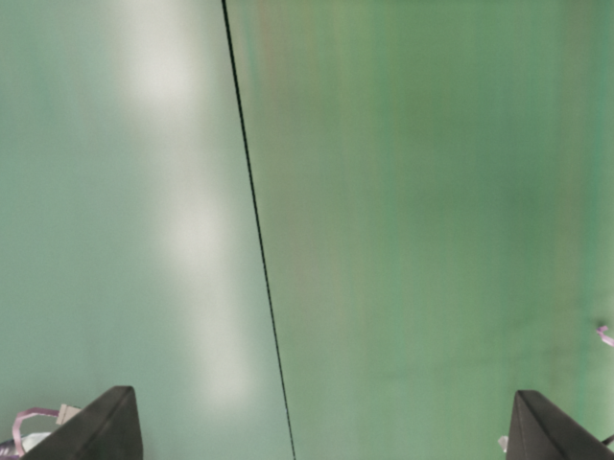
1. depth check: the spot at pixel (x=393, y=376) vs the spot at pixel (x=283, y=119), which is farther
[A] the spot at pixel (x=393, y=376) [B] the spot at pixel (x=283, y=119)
[A] the spot at pixel (x=393, y=376)
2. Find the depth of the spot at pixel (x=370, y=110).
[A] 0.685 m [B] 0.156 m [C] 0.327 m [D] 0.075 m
[B] 0.156 m
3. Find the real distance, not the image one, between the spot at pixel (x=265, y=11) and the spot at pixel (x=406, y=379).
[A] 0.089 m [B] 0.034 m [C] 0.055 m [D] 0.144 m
[A] 0.089 m
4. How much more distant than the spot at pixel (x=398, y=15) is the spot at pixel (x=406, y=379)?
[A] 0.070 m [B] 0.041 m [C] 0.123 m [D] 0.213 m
[B] 0.041 m
